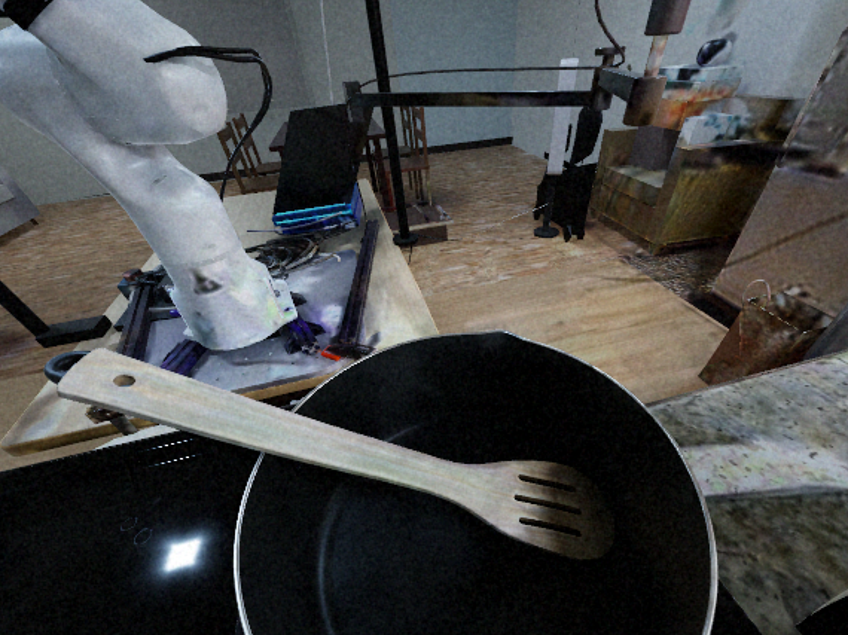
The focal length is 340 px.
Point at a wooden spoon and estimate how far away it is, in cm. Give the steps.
Position in the image: (201, 409)
Endpoints: (82, 358), (614, 526)
Apparent size = √((614 - 82)² + (526 - 358)²) = 558 px
Real size ≈ 29.8 cm
Depth = focal length × real size / apparent size = 340 × 29.8 / 558 = 18.2 cm
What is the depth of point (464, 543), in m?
0.22
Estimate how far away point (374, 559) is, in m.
0.22
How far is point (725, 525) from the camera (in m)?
0.29
